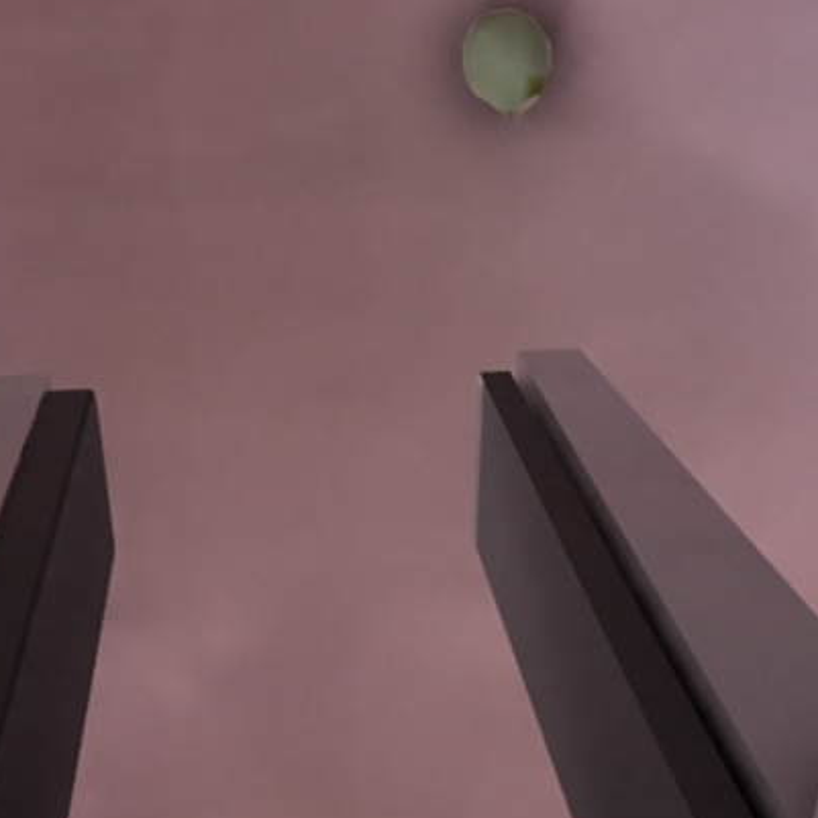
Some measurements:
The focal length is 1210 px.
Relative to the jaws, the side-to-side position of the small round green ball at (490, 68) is 4 cm right.
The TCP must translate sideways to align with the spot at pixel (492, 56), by 4 cm right.
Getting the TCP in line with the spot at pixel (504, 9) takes 4 cm right and 2 cm up.
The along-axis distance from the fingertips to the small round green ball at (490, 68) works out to 13 cm.
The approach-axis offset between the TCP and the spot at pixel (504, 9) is 13 cm.
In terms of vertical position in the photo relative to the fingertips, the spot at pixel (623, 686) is further down.
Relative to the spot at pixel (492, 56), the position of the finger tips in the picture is lower.
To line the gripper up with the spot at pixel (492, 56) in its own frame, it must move 1 cm up.
